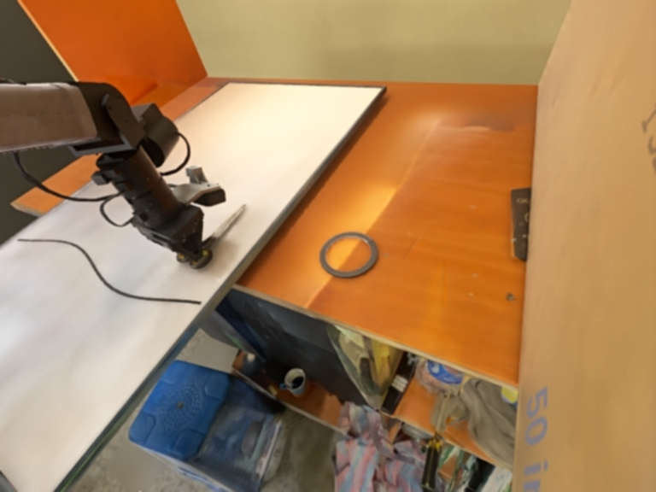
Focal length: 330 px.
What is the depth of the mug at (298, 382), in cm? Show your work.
Real size ≈ 12.6 cm
Edges: (285, 376), (310, 388)
Size in the image = √((310 − 285)² + (388 − 376)²) = 28 px
Depth = focal length × real size / size in the image = 330 × 12.6 / 28 = 148.5 cm
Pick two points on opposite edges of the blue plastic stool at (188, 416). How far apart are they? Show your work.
Real size ≈ 48.9 cm
Edges: (146, 401), (263, 444)
Size in the image = √((263 − 146)² + (444 − 401)²) = 125 px
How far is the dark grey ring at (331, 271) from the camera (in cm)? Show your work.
Real size ≈ 9.8 cm
Edges: (319, 254), (378, 254)
Size in the image = 378 − 319 = 59 px
Depth = focal length × real size / size in the image = 330 × 9.8 / 59 = 54.8 cm
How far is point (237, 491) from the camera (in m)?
1.222
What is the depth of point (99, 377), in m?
0.446
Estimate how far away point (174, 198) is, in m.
0.473
